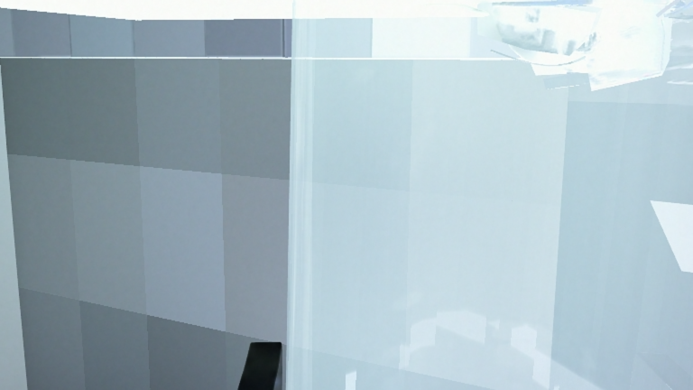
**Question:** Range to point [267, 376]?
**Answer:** Around 13.3 cm

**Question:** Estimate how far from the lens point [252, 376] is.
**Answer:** Around 13.4 cm

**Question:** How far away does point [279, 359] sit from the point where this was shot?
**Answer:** Around 14.2 cm

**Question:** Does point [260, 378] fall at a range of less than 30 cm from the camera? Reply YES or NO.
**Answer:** YES

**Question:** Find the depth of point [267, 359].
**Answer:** Around 14.1 cm

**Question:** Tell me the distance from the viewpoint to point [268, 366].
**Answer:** Around 13.8 cm

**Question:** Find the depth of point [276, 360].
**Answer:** Around 14.1 cm

